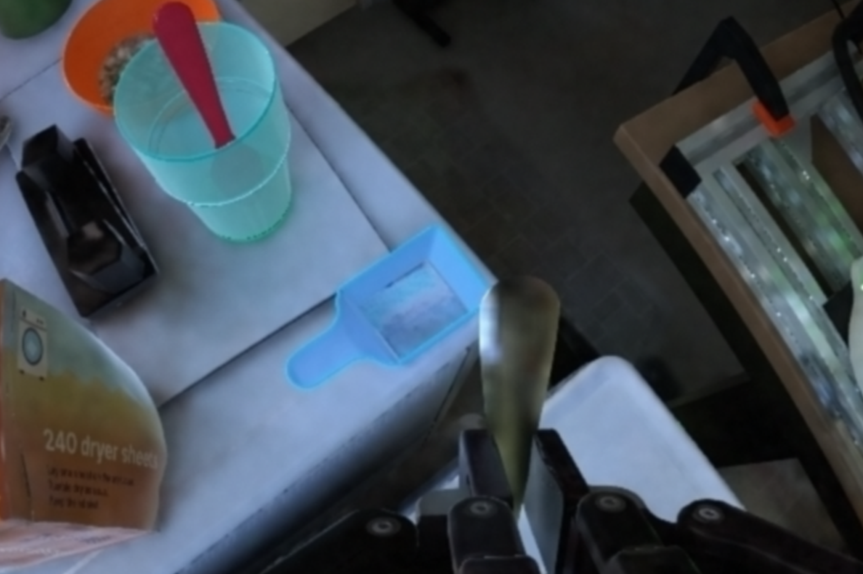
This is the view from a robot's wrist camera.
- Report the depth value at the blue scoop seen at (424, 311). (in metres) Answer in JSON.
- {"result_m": 0.451}
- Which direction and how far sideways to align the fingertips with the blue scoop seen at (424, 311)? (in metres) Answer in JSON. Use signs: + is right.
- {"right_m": -0.002}
